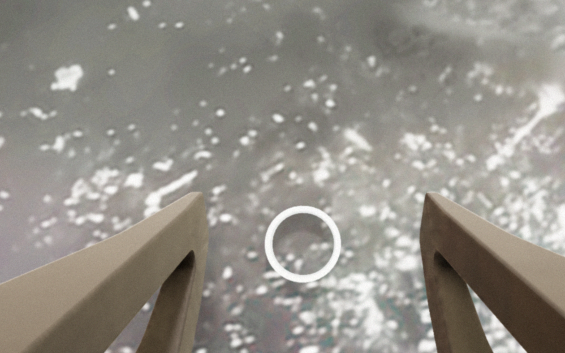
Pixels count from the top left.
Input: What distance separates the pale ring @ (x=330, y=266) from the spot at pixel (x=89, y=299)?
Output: approx. 8.1 cm
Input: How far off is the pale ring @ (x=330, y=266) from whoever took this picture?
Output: approx. 13.9 cm
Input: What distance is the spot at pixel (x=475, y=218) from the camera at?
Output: approx. 9.8 cm
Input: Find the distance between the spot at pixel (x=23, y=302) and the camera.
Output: approx. 6.5 cm
